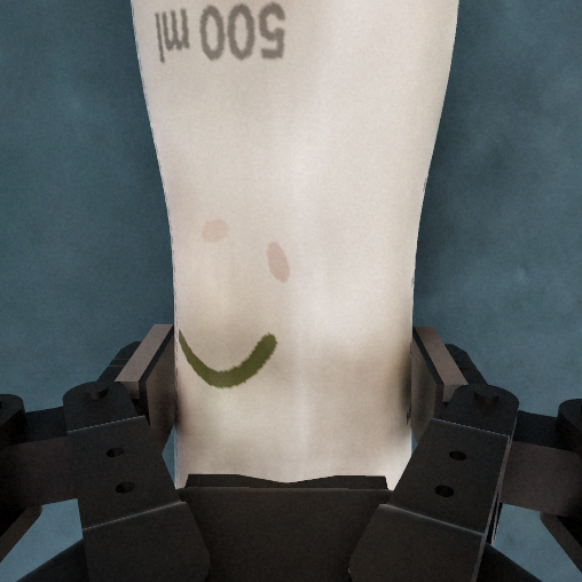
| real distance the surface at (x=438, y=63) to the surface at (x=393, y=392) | 2.6 inches |
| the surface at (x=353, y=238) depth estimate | 4.2 inches |
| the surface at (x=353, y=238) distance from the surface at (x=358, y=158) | 0.6 inches |
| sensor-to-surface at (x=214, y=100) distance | 3.8 inches |
